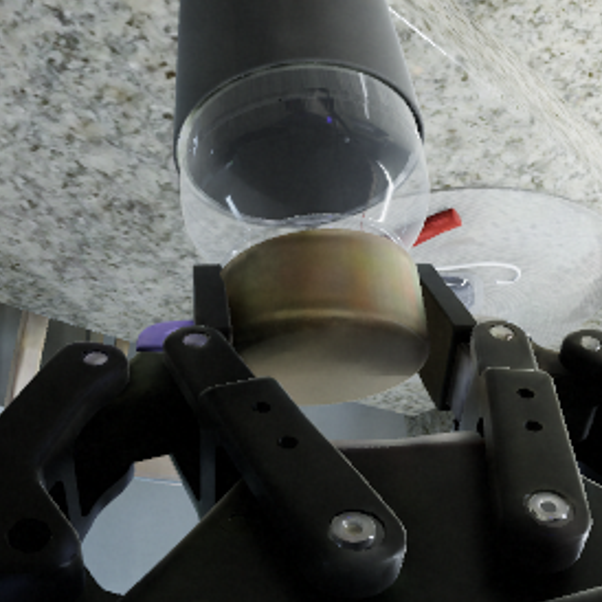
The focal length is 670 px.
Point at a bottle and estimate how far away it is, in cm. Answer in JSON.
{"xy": [247, 157], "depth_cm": 15.2}
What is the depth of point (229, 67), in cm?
16.4
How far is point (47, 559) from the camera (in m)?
0.072
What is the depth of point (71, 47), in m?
0.405
